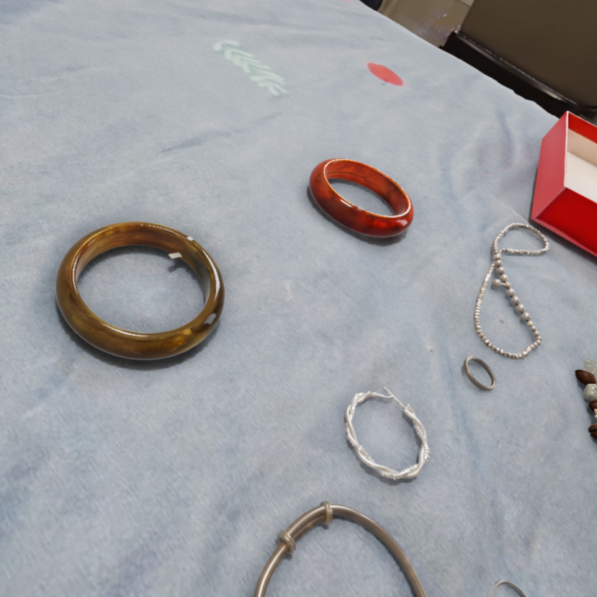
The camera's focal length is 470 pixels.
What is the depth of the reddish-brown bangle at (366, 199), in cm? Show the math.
Real size ≈ 7.5 cm
Opposite edges: (311, 172), (411, 222)
Apparent size = √((411 - 311)² + (222 - 172)²) = 112 px
Distance from the camera = focal length × real size / apparent size = 470 × 7.5 / 112 = 31.5 cm
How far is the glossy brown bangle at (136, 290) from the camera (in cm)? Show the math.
Real size ≈ 7.4 cm
Opposite edges: (55, 290), (224, 290)
Apparent size = 224 - 55 = 169 px
Distance from the camera = focal length × real size / apparent size = 470 × 7.4 / 169 = 20.6 cm
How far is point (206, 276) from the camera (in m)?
0.231
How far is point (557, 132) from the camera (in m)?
0.509
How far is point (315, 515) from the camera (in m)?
0.174
